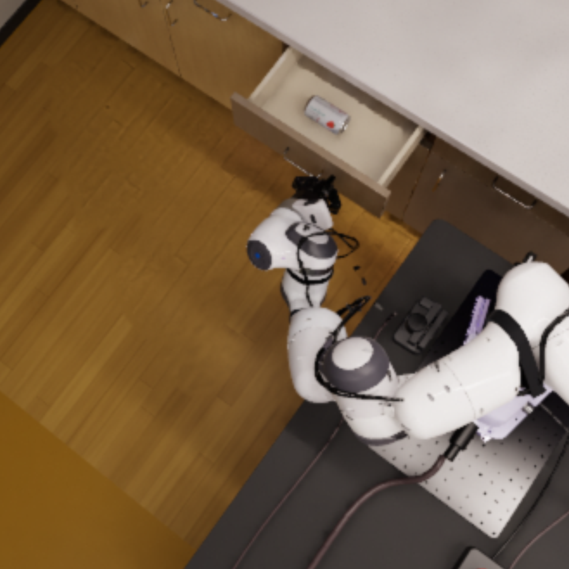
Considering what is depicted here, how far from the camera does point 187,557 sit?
250.4cm

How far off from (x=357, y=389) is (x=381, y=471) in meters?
0.433

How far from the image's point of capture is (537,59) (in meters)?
1.915

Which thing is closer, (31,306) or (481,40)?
(481,40)

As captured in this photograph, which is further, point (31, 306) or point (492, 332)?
point (31, 306)

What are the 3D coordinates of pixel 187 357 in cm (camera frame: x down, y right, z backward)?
(22.6, -30.5, -263.8)

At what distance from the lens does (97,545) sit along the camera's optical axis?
8.237 feet

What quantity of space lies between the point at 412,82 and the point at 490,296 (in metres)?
0.508

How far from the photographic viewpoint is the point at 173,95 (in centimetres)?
284.3

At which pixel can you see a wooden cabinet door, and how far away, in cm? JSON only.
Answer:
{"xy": [127, 6], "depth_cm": 248.2}

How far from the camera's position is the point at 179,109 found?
2.831 m

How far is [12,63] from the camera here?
9.441 ft

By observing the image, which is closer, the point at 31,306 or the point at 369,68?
the point at 369,68

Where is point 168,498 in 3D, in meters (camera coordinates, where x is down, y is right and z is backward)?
(0.639, -0.349, -2.541)

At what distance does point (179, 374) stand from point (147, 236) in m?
0.465

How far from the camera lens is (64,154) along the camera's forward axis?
9.174 feet

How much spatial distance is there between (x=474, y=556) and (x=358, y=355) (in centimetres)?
55.1

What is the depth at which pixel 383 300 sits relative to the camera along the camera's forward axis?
1.834 meters
